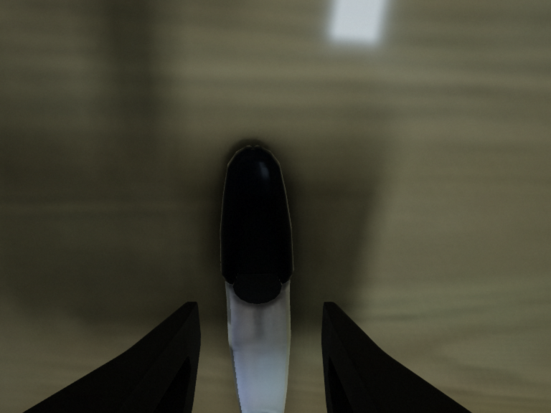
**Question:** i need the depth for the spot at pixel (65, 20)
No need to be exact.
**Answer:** about 9 cm

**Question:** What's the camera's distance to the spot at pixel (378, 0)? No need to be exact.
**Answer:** about 9 cm

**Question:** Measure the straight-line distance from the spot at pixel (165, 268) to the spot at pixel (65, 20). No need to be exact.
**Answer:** about 7 cm

